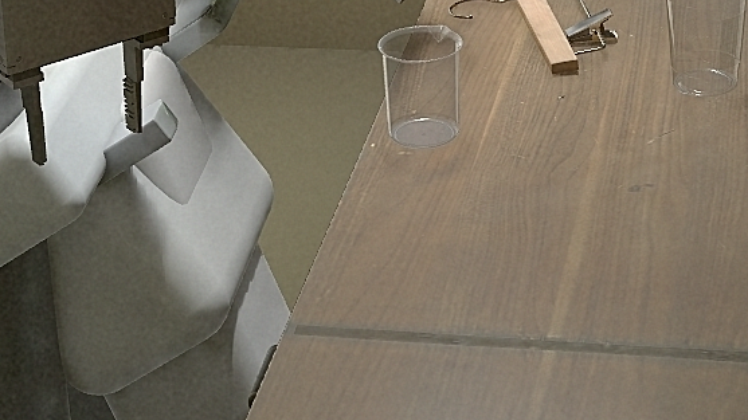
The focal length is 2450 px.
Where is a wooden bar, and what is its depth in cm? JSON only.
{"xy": [532, 10], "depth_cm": 252.6}
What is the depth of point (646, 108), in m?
2.337
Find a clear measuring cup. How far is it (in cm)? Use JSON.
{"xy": [418, 66], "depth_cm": 223.9}
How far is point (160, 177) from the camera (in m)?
2.492
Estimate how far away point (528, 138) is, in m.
2.292
